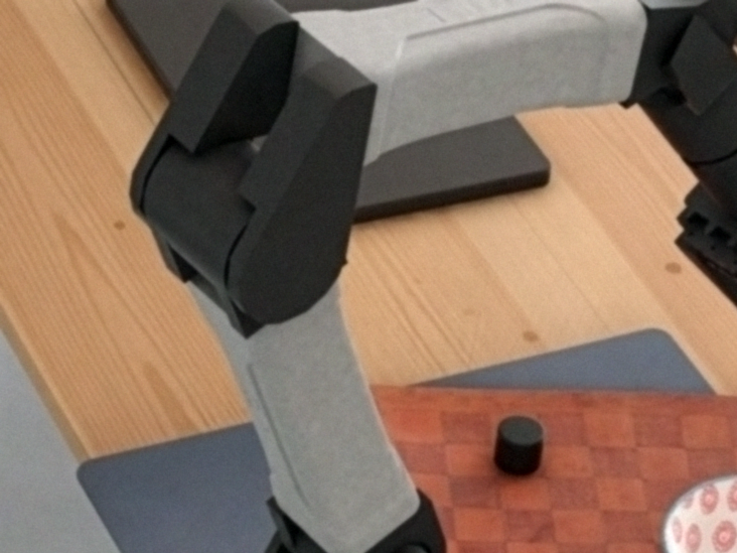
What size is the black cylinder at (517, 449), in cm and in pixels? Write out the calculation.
True size ≈ 3.6 cm
Edge pixels: (514, 474), (523, 416)
Apparent size = √((523 - 514)² + (474 - 416)²) = 59 px
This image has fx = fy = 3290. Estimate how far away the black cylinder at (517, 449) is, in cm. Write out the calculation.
Depth = focal length · true size / apparent size = 3290 · 3.6 / 59 = 200.7 cm
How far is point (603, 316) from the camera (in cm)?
210.3
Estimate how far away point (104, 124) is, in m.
2.21
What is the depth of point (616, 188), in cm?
221.0
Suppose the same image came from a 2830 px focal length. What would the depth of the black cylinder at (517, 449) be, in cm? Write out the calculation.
Depth = focal length · true size / apparent size = 2830 · 3.6 / 59 = 172.7 cm
